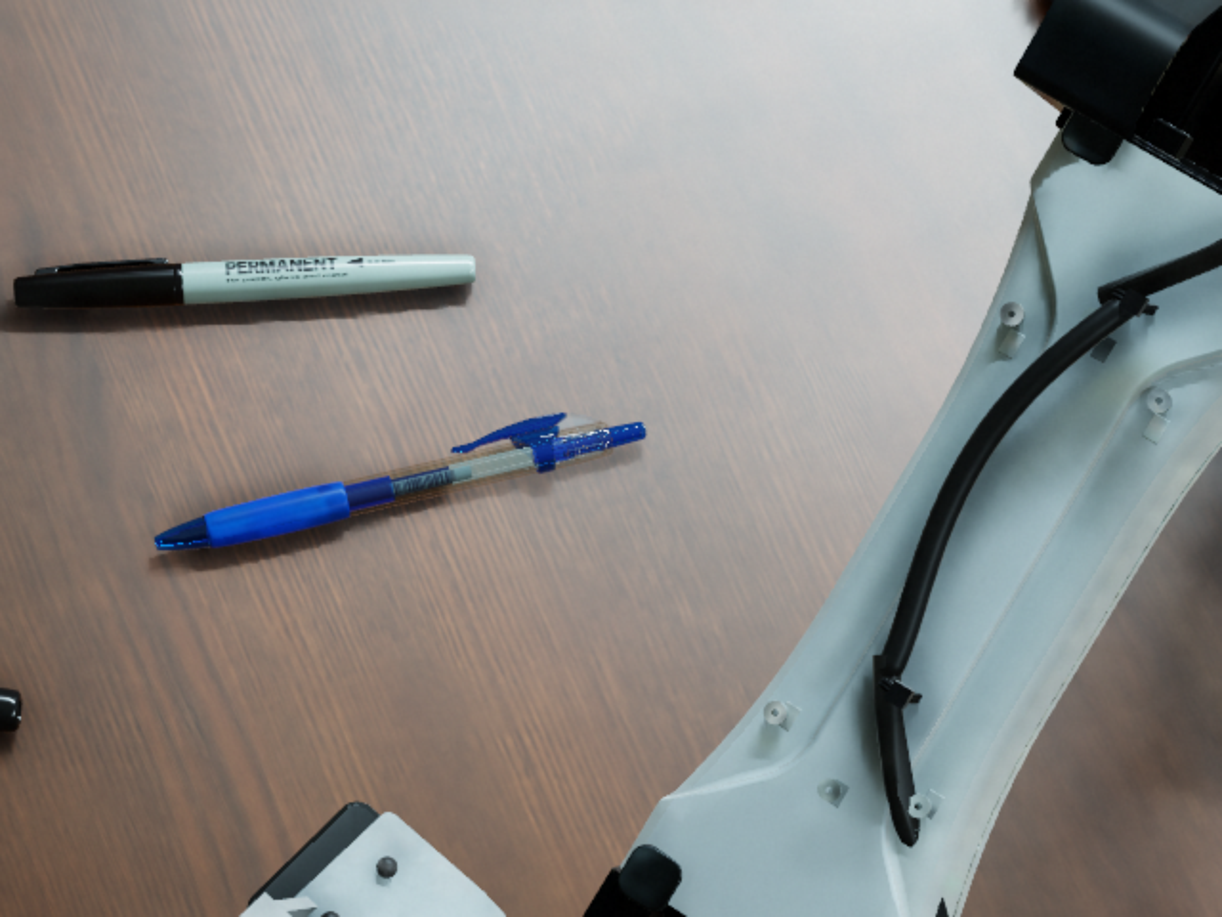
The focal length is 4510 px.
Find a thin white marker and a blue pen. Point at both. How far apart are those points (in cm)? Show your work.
Thin white marker: at (262, 281), depth ≈ 133.3 cm
Blue pen: at (230, 524), depth ≈ 130.0 cm
Offset in the image plane ≈ 7.2 cm
Depth offset = 133.3 - 130.0 = 3.3 cm
Straight-line distance = sqrt(offset in the image plane^2 + depth offset^2) = sqrt(7.2^2 + 3.3^2) = 7.9 cm
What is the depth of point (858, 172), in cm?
137.1
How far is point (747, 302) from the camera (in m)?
1.35
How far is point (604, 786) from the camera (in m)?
1.28
